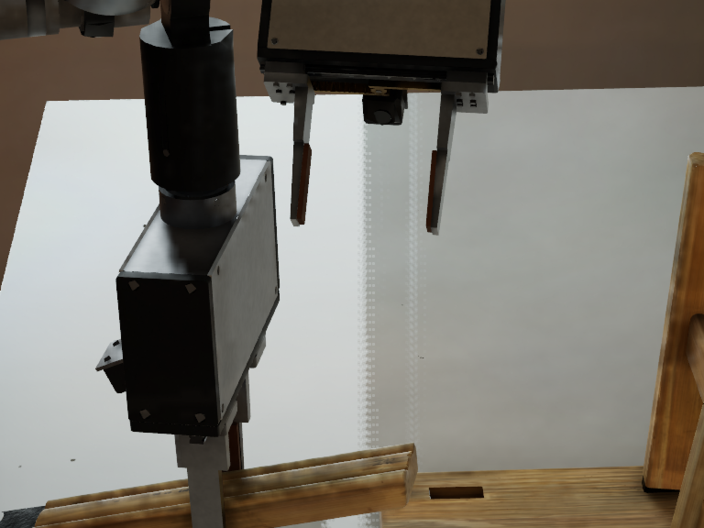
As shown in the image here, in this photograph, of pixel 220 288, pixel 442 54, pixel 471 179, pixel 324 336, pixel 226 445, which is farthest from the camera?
pixel 471 179

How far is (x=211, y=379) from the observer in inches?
38.77

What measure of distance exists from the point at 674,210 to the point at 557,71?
1119mm

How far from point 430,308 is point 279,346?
0.123m

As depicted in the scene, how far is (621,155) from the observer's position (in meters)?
1.819

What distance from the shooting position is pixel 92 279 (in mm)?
1636

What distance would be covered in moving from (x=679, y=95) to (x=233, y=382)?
0.996 meters

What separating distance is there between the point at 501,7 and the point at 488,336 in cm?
35.7

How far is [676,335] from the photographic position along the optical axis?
50.78 inches

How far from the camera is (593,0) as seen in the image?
9.119 feet

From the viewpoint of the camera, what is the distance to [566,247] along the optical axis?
1.673m

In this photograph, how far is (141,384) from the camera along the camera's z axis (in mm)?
993

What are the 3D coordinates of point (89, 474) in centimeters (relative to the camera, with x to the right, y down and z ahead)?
(-17.3, 13.8, 139.9)

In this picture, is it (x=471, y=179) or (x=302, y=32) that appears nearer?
(x=302, y=32)

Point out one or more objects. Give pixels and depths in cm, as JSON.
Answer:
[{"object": "wooden stool leg", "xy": [283, 486], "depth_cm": 108.0}]

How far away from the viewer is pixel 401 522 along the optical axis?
1302 mm

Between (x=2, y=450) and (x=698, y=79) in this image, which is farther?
(x=698, y=79)

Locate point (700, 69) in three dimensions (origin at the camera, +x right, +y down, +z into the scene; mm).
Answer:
(464, -259, 2829)
